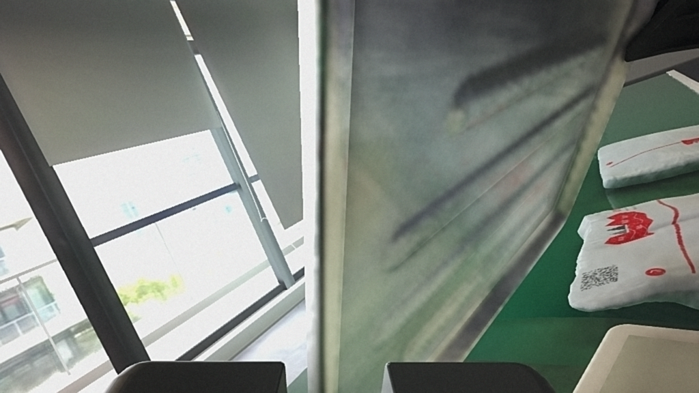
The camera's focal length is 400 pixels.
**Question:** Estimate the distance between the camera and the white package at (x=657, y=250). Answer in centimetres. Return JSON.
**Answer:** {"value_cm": 53.7}

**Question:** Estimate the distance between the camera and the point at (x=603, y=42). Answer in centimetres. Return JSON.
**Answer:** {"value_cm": 24.1}

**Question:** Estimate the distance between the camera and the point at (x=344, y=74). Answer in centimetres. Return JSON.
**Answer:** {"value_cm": 6.3}

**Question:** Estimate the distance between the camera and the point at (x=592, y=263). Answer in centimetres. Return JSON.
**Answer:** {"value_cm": 59.7}

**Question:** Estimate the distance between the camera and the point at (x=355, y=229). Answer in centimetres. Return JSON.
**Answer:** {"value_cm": 11.0}

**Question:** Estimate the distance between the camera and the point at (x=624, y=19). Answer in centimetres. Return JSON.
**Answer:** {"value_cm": 27.7}

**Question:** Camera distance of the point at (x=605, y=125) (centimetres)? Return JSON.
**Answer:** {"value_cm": 32.6}

